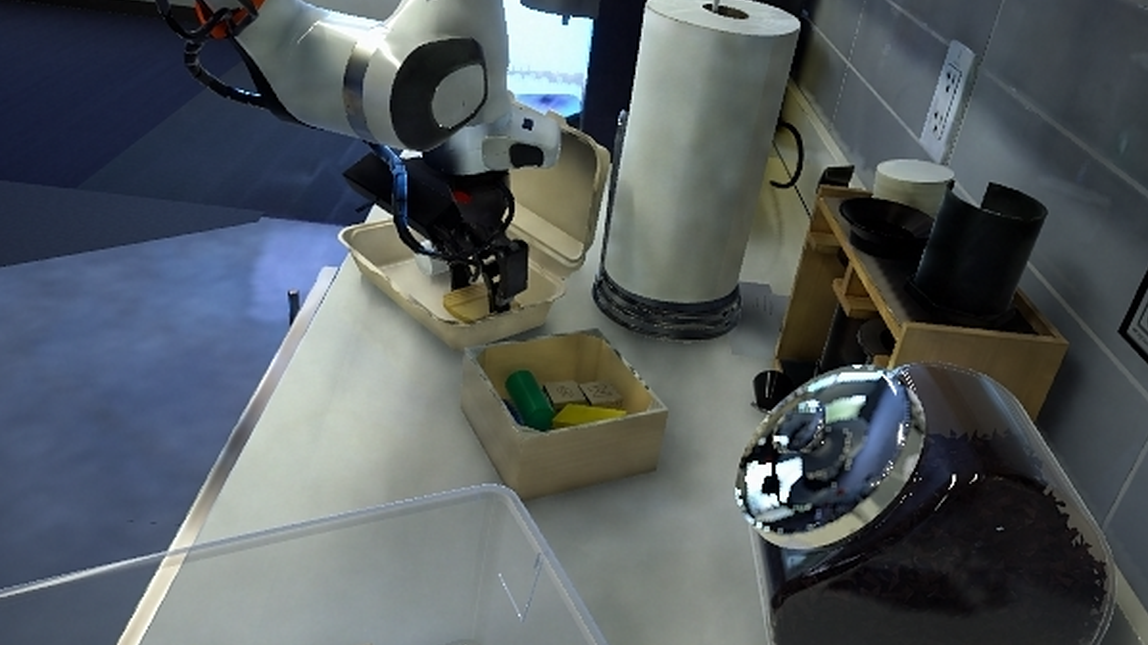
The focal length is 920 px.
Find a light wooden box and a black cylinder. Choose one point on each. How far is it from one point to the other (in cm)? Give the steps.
Light wooden box: at (588, 463), depth ≈ 72.7 cm
Black cylinder: at (981, 294), depth ≈ 63.5 cm
Gap across the image ≈ 30.3 cm
Depth gap = 72.7 - 63.5 = 9.2 cm
Straight-line distance = sqrt(gap across the image^2 + depth gap^2) = sqrt(30.3^2 + 9.2^2) = 31.7 cm
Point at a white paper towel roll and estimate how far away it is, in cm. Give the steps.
Position in the image: (709, 68)
Opposite edges: (625, 134), (767, 162)
Size in pixels = sqrt((767 - 625)^2 + (162 - 134)^2) = 145 px
Actual size ≈ 14.1 cm
Distance = focal length * actual size / size in pixels = 920 * 14.1 / 145 = 89.5 cm
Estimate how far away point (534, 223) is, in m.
0.99
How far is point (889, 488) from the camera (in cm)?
50.7
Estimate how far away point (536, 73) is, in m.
1.76
